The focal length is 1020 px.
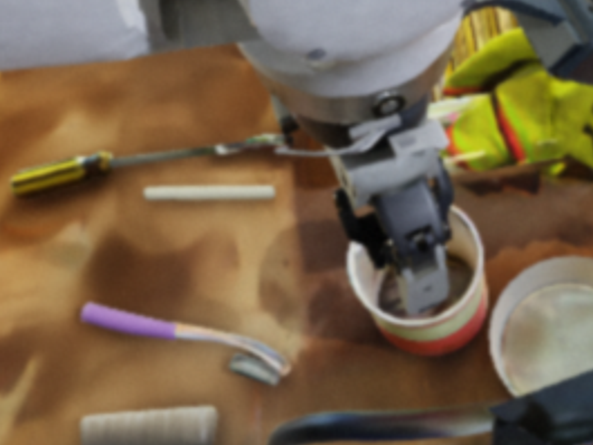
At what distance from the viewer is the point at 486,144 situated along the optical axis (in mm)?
623

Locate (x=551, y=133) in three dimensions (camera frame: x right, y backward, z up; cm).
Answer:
(15.9, -61.9, 5.6)

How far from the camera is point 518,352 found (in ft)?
1.984

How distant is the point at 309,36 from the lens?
27.3cm

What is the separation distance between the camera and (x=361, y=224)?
0.428 m

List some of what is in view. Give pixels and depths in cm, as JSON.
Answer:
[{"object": "white rod", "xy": [168, 191], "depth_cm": 70.0}, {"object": "screwdriver", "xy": [77, 173], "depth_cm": 71.4}]

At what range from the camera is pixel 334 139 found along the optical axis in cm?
38.4

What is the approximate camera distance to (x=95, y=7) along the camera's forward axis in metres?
0.274

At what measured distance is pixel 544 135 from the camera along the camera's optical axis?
2.028 ft

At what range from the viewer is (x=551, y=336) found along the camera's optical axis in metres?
0.603
